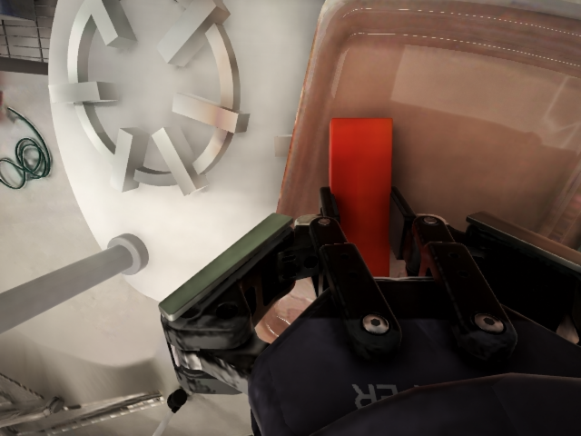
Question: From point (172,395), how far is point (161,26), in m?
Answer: 1.144 m

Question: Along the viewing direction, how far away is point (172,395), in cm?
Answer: 105.2 cm

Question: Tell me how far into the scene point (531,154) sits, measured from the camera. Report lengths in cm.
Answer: 15.1 cm

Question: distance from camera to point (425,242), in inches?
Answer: 4.3 in

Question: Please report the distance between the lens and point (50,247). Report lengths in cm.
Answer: 108.3 cm

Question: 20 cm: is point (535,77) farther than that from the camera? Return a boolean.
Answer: false

